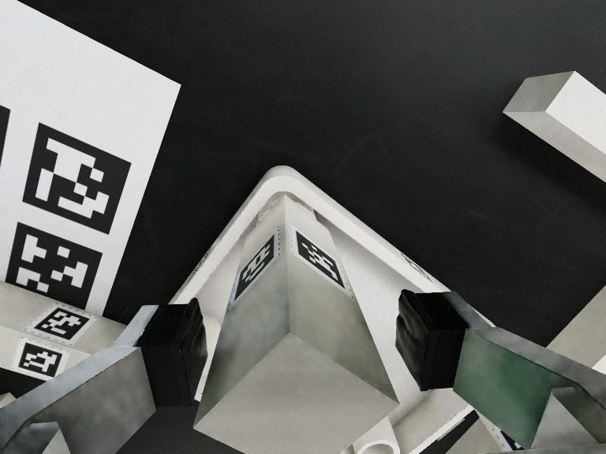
In this photo, of the spot at (572,433) and the spot at (480,380), the one closer to the camera is the spot at (572,433).
Comparing the white desk leg at pixel (259,378) with the spot at (43,57), the nearer to the camera is the white desk leg at pixel (259,378).
The spot at (406,255) is at a depth of 199 mm.
From the lens, the spot at (125,364) is about 59 mm away.
In camera coordinates, the spot at (466,97) has a depth of 166 mm.
In camera coordinates, the spot at (91,442) has a depth of 55 mm.
